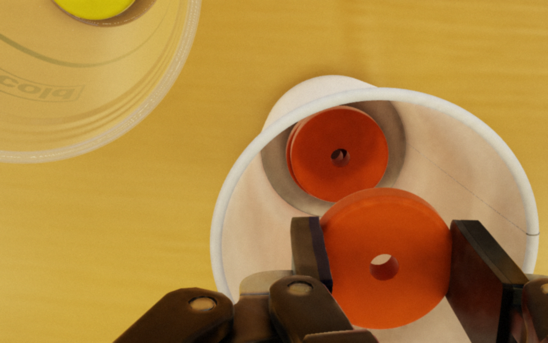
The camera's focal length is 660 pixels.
- In this image, is the orange disc at column 342, row 119 over 0.1m away from the camera? Reply YES or NO.
= YES
- please estimate depth for the spot at pixel column 255, row 191
In metres, please. Digits only.
= 0.245
- Please tell me the depth of the spot at pixel column 170, row 233 as seen from the camera. In metres, please. Digits only.
= 0.291
- Less than 0.4m between the lens and the spot at pixel column 349, row 240? Reply YES or NO.
= YES
- How far is the spot at pixel column 234, row 114 from where the picture was taken (metres)? Digits only.
= 0.275
- Determine whether the spot at pixel column 166, row 163 is positioned farther from the camera than the spot at pixel column 453, row 198. Reply YES or NO.
= YES
